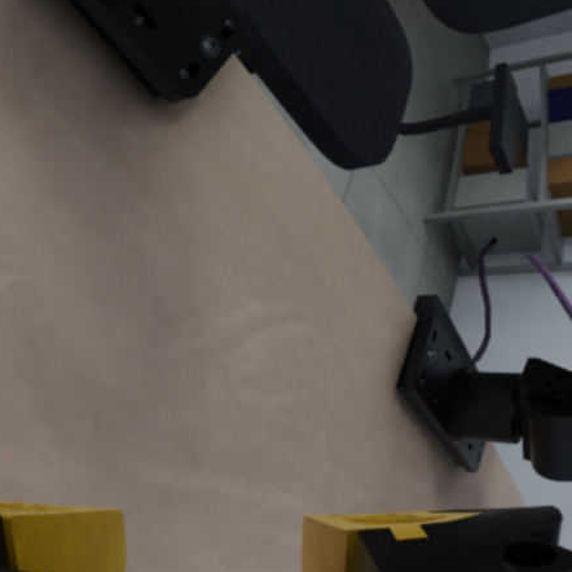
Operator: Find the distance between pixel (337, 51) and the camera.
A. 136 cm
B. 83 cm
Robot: B.
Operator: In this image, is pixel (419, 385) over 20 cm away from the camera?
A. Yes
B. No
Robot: A.
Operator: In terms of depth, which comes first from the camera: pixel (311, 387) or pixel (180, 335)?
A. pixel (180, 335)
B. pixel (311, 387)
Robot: A.
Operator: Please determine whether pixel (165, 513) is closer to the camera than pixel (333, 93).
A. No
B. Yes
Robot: B.
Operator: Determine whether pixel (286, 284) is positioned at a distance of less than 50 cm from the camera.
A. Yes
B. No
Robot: A.
